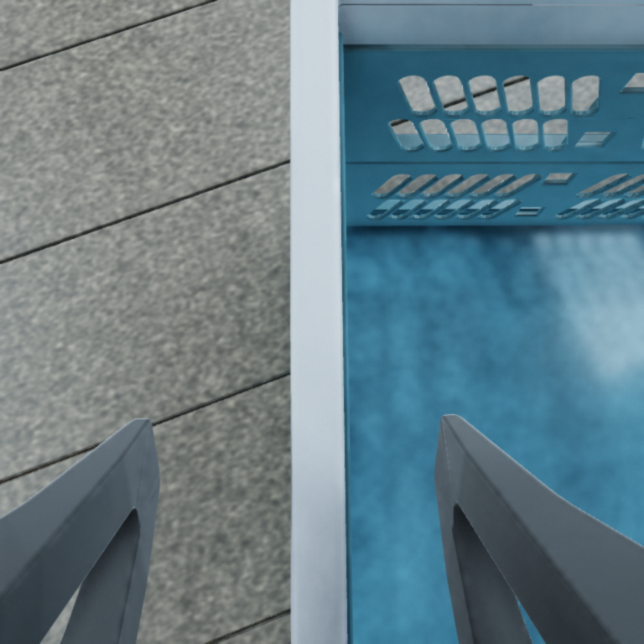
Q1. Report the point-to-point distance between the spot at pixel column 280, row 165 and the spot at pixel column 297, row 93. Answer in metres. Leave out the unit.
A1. 0.161

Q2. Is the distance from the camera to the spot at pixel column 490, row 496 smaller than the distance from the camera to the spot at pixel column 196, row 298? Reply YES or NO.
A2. YES

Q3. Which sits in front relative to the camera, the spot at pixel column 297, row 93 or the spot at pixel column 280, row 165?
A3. spot at pixel column 297, row 93

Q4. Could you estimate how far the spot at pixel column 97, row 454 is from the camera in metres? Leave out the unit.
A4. 0.095

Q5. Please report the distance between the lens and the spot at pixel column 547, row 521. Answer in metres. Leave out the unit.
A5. 0.075

